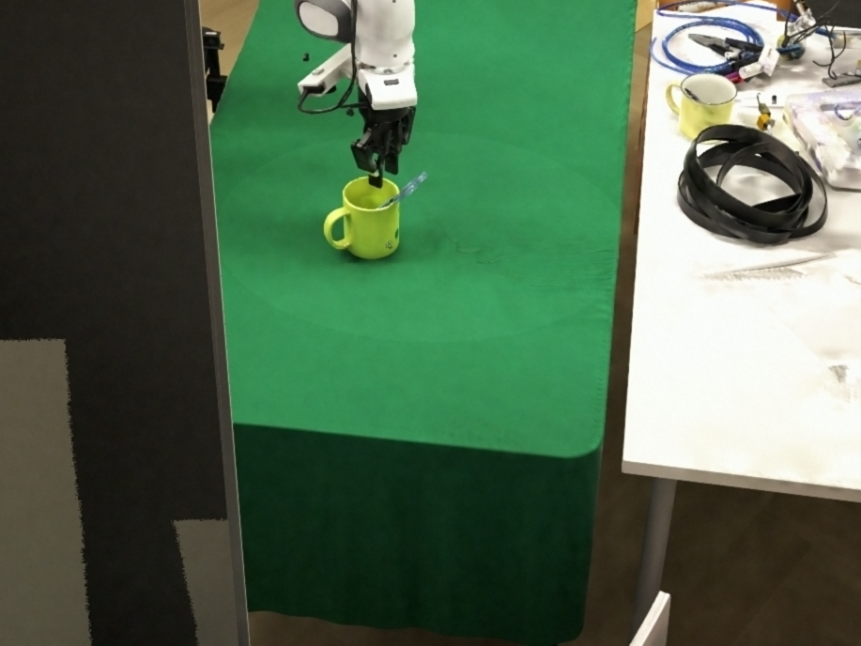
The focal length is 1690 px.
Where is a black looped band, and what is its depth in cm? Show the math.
Position in the image: (730, 202)
Endpoints: (691, 144), (808, 203)
Apparent span = √((808 − 691)² + (203 − 144)²) = 131 px
True span ≈ 21.6 cm
Depth = focal length × true span / apparent span = 1690 × 21.6 / 131 = 278.7 cm
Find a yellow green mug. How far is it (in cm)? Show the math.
Position in the image: (368, 233)
Endpoints: (361, 257), (362, 177)
Apparent span = √((362 − 361)² + (257 − 177)²) = 80 px
True span ≈ 12.1 cm
Depth = focal length × true span / apparent span = 1690 × 12.1 / 80 = 255.6 cm
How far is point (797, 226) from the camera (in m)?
2.703
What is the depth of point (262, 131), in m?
2.811
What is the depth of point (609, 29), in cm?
309.8
